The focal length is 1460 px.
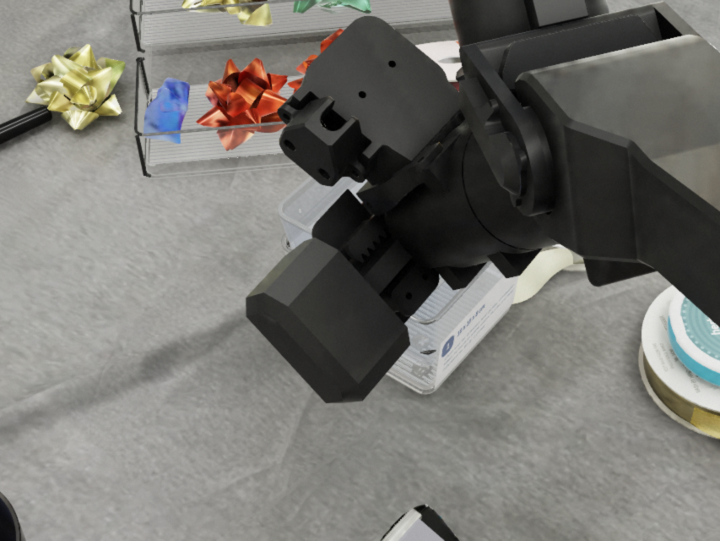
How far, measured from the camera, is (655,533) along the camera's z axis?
715 millimetres

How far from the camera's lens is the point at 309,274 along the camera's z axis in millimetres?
587

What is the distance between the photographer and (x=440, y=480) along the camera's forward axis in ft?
2.44

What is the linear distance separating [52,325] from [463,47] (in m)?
0.40

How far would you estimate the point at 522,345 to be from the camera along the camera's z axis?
0.80 m

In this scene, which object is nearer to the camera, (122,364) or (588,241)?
(588,241)

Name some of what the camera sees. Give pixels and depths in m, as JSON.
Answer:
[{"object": "gold bow", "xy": [73, 82], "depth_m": 0.931}]

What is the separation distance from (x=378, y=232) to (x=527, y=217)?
0.321 feet

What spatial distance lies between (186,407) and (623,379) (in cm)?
23.5

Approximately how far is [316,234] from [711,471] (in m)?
0.26

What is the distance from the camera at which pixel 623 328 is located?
0.81 metres

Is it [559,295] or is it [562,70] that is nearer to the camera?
[562,70]

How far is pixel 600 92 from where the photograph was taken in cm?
44.8

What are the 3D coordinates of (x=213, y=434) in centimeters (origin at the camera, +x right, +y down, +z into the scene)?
(-7.7, 8.7, 77.1)

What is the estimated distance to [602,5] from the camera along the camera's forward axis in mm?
532

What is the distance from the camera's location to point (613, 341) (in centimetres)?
80.0

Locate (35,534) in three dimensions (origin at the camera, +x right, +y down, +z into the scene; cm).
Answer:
(-16.4, 13.4, 73.6)

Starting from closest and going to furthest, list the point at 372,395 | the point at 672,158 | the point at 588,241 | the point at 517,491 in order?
the point at 672,158, the point at 588,241, the point at 517,491, the point at 372,395
